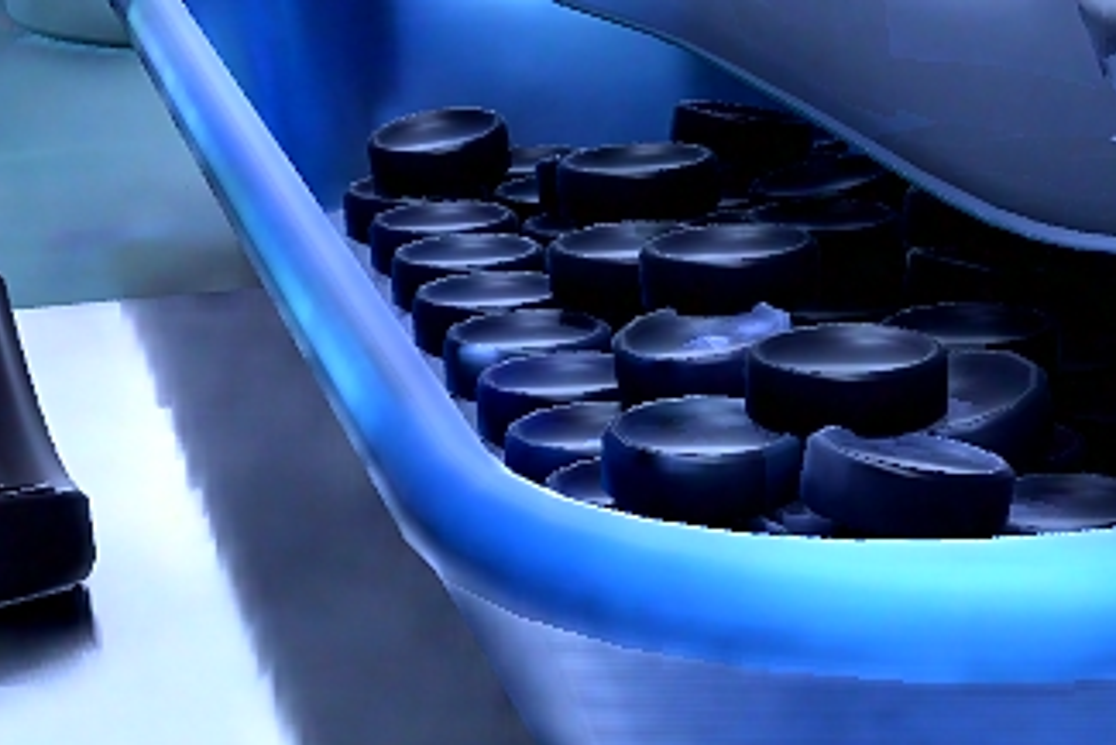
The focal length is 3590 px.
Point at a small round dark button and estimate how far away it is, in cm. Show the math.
Position in the image: (633, 193)
Opposite edges: (557, 187), (717, 180)
Apparent span = √((717 − 557)² + (187 − 180)²) = 160 px
Physical span ≈ 1.6 cm
Depth = focal length × physical span / apparent span = 3590 × 1.6 / 160 = 35.9 cm
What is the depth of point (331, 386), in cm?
22.9
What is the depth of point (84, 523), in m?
0.286
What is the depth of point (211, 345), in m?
0.377
